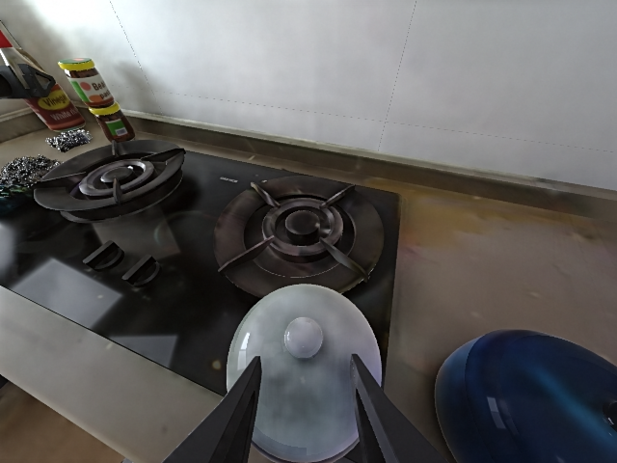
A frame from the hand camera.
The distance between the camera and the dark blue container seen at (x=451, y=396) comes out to 182mm.
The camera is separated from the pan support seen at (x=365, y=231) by 321mm.
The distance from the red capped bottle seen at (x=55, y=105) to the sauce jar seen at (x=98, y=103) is 186mm.
